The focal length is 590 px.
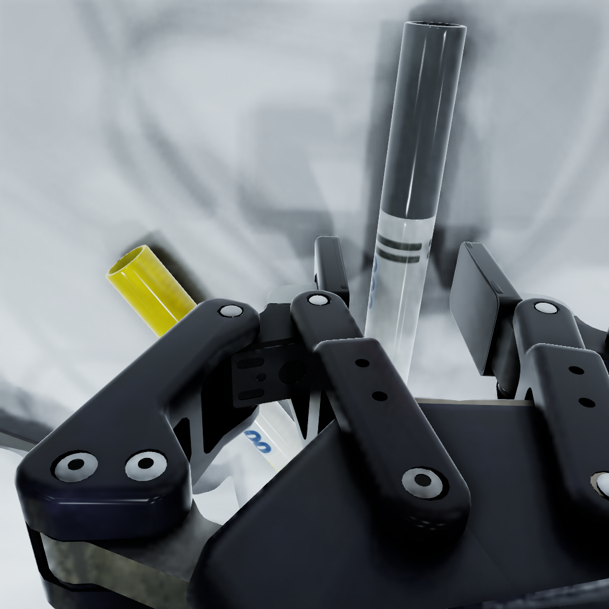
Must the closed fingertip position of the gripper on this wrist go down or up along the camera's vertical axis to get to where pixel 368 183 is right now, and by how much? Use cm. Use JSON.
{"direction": "up", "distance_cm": 2.3}

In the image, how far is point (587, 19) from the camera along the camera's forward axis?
14.4 centimetres

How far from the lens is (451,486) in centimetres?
7.6

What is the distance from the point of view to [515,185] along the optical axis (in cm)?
16.5

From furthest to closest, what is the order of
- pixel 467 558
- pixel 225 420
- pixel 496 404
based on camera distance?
pixel 225 420, pixel 496 404, pixel 467 558

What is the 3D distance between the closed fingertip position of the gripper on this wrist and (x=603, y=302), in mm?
67

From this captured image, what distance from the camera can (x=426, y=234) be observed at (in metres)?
0.156

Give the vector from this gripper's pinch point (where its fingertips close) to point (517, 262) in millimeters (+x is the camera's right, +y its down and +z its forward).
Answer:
(37, -2, 3)

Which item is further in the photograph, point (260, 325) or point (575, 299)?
point (575, 299)

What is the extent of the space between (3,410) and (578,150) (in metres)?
0.198

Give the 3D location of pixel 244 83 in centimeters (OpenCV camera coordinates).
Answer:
(-1.5, -5.7, 15.1)

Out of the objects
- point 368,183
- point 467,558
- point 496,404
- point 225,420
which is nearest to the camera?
point 467,558

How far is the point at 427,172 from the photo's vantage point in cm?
14.7

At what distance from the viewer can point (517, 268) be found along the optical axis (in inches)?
6.97

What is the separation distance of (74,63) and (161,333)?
74 millimetres

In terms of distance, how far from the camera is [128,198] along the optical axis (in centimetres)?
16.6

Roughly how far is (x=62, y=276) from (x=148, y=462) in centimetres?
11.2

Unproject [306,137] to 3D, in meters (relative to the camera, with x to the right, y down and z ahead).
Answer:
(0.001, -0.045, 0.158)

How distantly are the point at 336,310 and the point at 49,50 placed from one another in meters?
0.099

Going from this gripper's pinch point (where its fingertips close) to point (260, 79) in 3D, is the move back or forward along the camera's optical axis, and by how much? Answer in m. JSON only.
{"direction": "back", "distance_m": 0.023}

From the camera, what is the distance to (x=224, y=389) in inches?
4.88

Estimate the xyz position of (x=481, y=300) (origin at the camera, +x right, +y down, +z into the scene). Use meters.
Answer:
(0.044, -0.001, 0.148)

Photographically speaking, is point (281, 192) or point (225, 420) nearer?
point (225, 420)

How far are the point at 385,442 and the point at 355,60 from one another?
10.4 centimetres

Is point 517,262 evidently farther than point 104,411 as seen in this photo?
Yes

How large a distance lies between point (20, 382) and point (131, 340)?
42mm

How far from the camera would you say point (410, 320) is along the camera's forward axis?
0.169 meters
